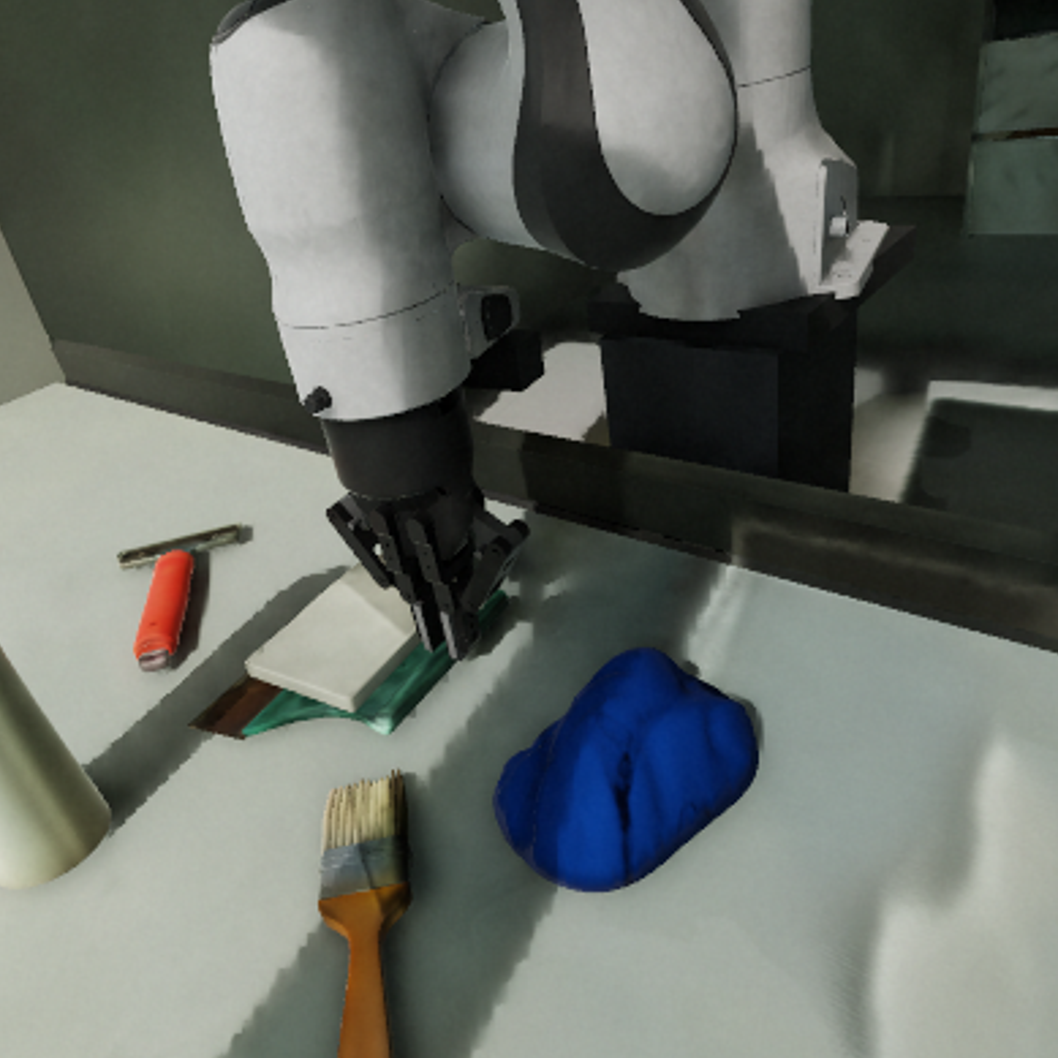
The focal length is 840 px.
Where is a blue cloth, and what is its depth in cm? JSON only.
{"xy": [667, 754], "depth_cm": 37.3}
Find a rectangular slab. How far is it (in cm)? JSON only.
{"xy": [322, 640], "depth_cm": 53.0}
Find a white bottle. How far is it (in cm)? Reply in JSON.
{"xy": [33, 811], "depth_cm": 41.0}
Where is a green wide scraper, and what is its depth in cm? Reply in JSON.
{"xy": [248, 708], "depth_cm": 51.0}
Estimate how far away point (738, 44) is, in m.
0.502
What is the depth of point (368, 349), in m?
0.375
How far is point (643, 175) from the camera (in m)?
0.310
